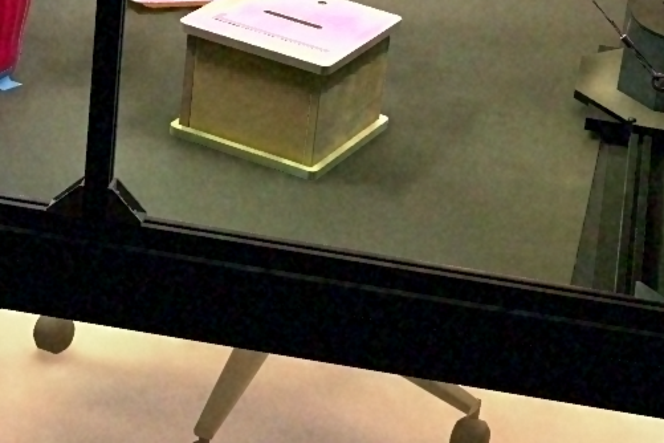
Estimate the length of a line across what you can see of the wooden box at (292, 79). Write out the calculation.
Real span ~ 19.4 cm
Opposite edges: (185, 47), (381, 106)
Span in the image = sqrt((381 - 185)**2 + (106 - 47)**2) = 205 px
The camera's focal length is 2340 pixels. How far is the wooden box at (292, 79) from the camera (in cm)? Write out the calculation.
Distance from the camera = focal length * real span / span in the image = 2340 * 19.4 / 205 = 221.4 cm
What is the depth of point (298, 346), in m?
1.94
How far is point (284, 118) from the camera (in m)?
2.04
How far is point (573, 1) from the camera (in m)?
2.50
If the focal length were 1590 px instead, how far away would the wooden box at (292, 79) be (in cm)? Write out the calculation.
Distance from the camera = focal length * real span / span in the image = 1590 * 19.4 / 205 = 150.5 cm
